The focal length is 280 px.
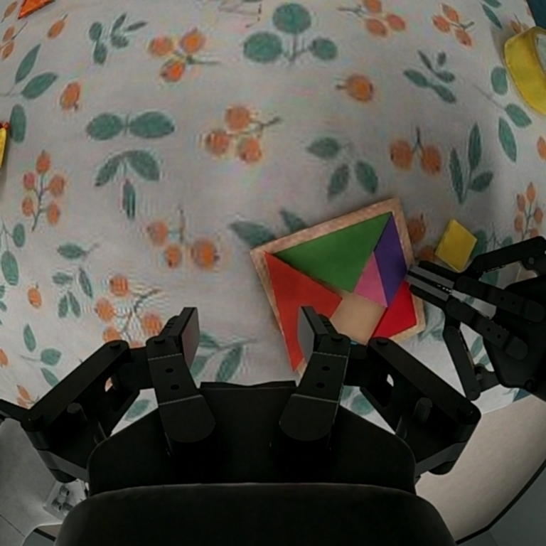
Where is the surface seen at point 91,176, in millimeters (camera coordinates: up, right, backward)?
(77, -145, -183)

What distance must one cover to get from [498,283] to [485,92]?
193mm

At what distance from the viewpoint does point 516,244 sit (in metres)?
0.138

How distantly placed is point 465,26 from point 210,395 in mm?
368

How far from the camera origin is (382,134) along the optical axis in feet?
0.616

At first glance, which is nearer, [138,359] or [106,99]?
[138,359]

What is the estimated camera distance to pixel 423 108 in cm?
18.2

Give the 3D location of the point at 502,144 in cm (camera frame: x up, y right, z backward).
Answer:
(12.6, 22.5, -19.0)

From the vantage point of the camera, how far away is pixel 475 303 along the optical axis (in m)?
0.228

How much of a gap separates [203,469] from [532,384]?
0.205m

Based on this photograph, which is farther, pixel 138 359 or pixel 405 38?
pixel 405 38

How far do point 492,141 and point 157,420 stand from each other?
0.317 meters

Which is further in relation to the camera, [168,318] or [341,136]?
[168,318]

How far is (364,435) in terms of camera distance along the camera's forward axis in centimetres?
6.1

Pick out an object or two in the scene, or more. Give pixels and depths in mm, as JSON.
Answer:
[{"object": "wooden tangram tray", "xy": [287, 241], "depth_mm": 198}]

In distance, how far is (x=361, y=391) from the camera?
0.111 meters

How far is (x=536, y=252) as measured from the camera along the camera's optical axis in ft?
0.417

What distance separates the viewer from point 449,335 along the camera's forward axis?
6.51 inches
